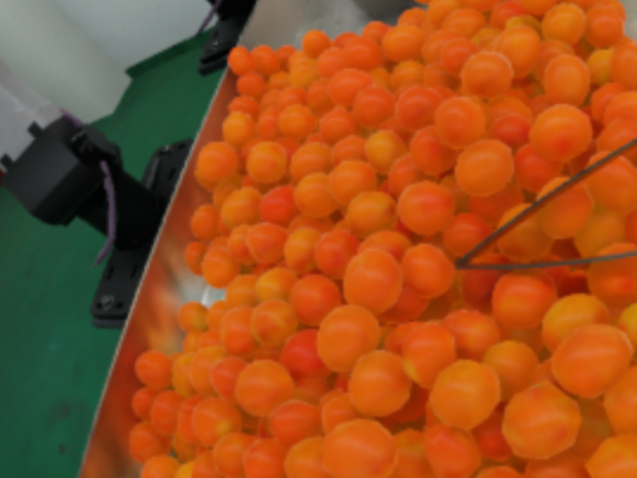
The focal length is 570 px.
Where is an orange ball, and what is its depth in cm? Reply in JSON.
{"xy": [346, 339], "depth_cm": 25.5}
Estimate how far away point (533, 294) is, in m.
0.24
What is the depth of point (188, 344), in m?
0.39
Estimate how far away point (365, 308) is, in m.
0.27
